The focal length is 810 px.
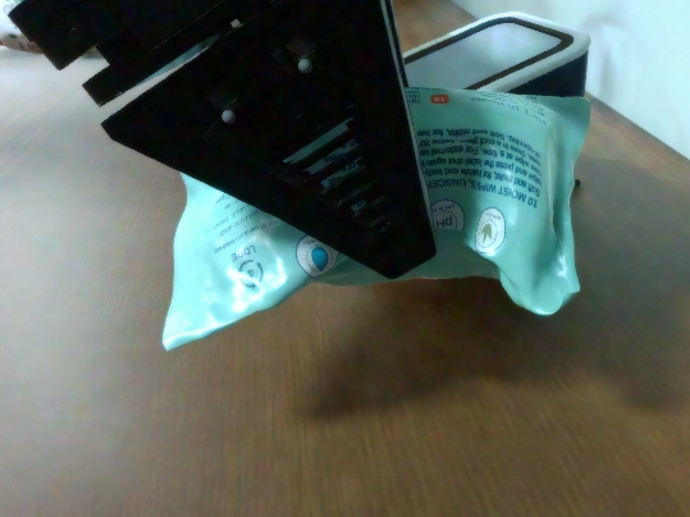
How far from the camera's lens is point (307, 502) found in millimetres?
212

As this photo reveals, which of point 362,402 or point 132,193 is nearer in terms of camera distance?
point 362,402

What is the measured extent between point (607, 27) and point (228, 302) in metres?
0.482

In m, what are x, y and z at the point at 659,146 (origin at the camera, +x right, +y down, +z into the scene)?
(0.202, -0.072, 0.501)

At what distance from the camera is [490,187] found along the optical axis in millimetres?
209

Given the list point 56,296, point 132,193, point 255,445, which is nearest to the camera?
point 255,445

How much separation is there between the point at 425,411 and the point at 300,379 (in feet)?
0.142

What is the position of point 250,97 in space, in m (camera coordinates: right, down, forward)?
(-0.020, -0.035, 0.183)

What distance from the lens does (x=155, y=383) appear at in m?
0.266

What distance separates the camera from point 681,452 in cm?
22.3

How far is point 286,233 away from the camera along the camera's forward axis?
0.214 meters

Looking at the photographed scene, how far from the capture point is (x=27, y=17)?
171mm

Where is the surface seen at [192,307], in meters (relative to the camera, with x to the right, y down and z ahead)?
(-0.039, 0.013, 0.218)

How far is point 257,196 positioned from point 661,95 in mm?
396

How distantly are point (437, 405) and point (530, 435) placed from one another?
3.1 centimetres

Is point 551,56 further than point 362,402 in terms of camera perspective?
Yes

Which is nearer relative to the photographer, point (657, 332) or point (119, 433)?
point (119, 433)

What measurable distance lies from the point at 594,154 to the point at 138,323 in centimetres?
30.4

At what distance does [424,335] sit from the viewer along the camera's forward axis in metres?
0.288

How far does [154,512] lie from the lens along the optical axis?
212 millimetres

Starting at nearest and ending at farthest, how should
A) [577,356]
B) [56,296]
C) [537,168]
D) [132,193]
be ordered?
[537,168] < [577,356] < [56,296] < [132,193]

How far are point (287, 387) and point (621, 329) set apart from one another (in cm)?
12.3

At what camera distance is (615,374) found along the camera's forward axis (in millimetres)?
262
